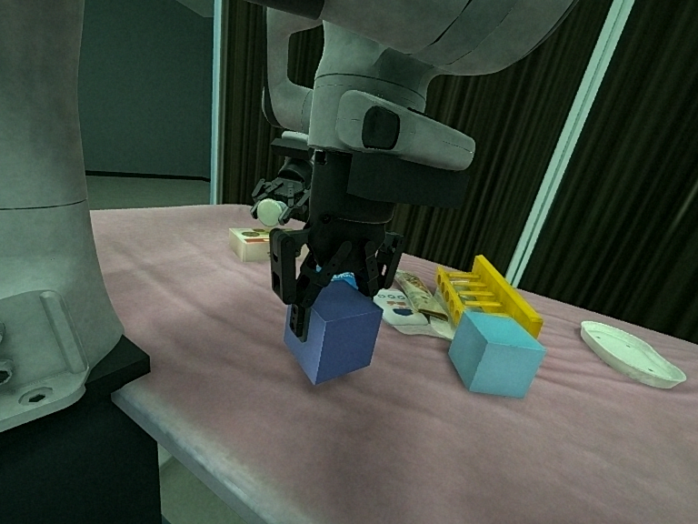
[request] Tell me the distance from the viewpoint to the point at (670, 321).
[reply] 30.4 in
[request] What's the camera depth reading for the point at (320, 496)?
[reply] 7.8 in
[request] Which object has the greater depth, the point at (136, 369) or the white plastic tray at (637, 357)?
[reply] the white plastic tray at (637, 357)
